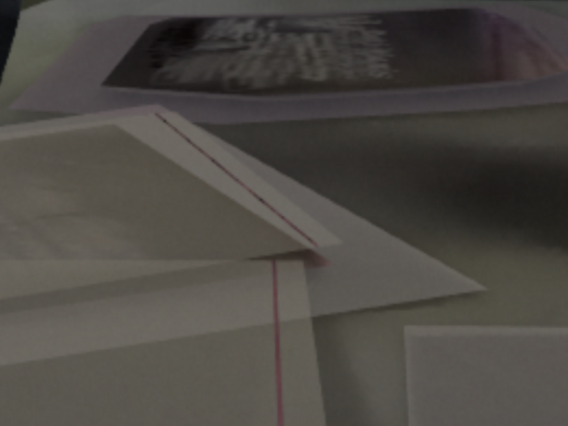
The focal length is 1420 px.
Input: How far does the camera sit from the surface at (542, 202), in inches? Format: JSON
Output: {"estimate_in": 15.2}
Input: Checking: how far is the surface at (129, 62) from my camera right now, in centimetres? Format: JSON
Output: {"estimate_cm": 55.2}
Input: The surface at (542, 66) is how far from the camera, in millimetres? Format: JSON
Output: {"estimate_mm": 515}
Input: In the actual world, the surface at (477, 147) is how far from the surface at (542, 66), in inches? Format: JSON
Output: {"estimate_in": 3.6}
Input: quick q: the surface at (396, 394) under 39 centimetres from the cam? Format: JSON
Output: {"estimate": true}
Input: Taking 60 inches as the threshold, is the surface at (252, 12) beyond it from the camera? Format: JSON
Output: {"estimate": false}
